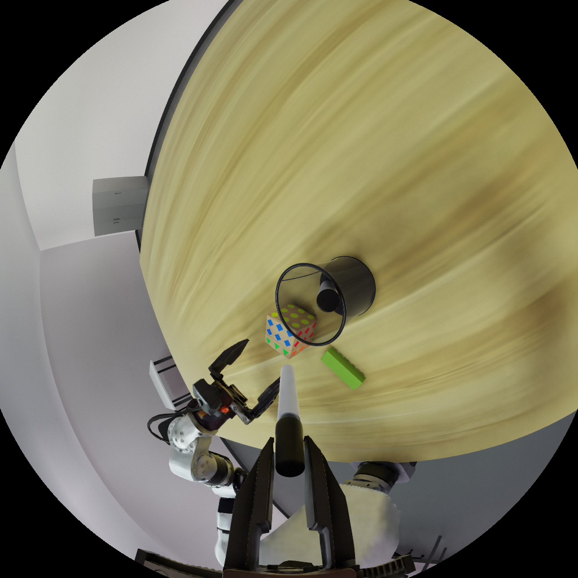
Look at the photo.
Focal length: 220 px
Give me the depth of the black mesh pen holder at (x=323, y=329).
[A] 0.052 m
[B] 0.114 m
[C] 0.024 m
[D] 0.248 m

D

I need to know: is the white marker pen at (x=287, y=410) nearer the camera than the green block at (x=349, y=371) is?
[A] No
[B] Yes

B

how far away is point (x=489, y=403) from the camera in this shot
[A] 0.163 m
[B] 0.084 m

A

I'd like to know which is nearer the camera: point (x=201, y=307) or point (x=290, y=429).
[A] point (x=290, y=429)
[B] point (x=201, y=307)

A

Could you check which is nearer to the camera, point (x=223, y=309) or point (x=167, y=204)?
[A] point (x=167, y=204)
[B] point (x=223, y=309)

B

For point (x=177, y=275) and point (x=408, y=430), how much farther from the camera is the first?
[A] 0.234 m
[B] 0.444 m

B

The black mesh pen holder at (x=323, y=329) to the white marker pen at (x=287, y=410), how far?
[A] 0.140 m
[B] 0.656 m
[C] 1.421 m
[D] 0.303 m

A

